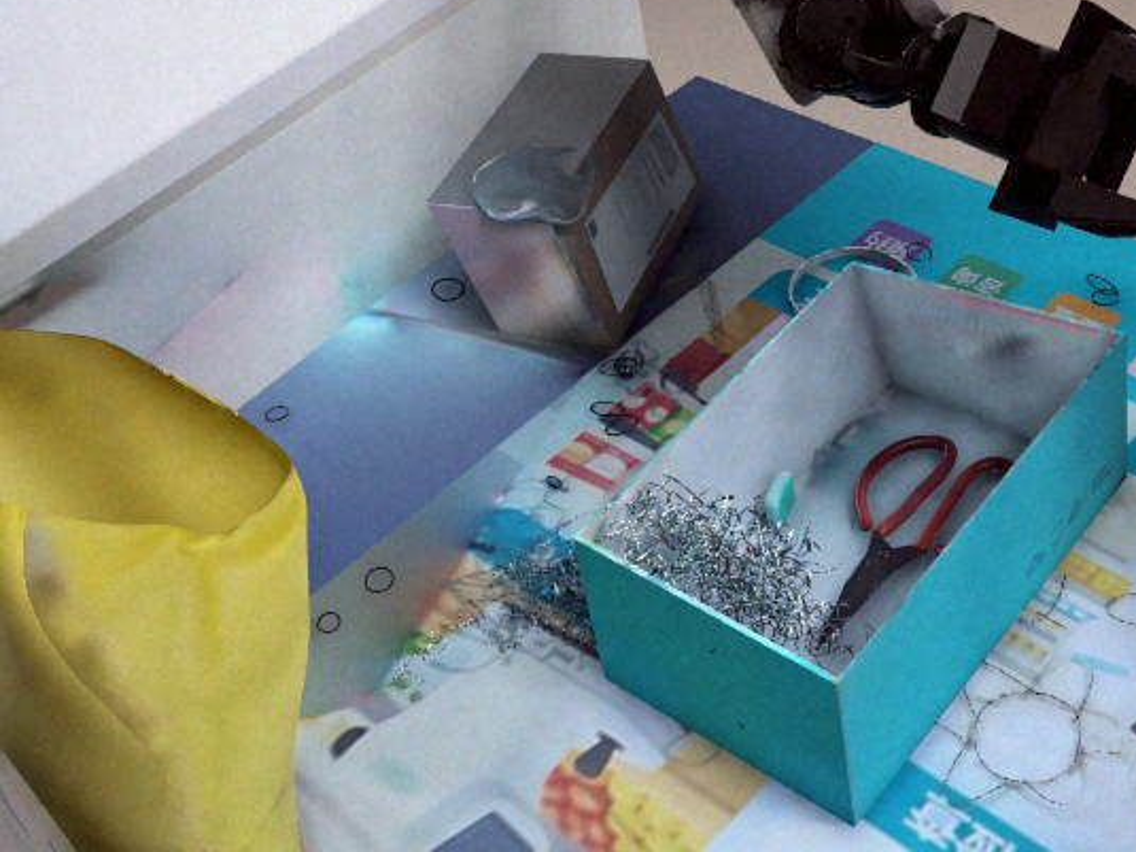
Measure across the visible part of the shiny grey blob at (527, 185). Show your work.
Real size ≈ 7.5 cm
Opposite edges: (471, 185), (592, 185)
Apparent size = 592 - 471 = 121 px
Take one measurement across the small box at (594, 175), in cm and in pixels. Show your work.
Real size ≈ 19.8 cm
Opposite edges: (490, 313), (662, 88)
Apparent size = √((662 - 490)² + (313 - 88)²) = 283 px
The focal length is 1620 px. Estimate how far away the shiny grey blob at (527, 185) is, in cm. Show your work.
Depth = focal length × real size / apparent size = 1620 × 7.5 / 121 = 100.4 cm
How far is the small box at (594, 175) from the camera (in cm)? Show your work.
Depth = focal length × real size / apparent size = 1620 × 19.8 / 283 = 113.3 cm
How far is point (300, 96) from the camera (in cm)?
102.3
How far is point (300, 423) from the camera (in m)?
1.052
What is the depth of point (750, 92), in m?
2.649
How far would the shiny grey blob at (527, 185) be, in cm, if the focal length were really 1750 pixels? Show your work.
Depth = focal length × real size / apparent size = 1750 × 7.5 / 121 = 108.5 cm
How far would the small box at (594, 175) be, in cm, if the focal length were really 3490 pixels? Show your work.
Depth = focal length × real size / apparent size = 3490 × 19.8 / 283 = 244.2 cm
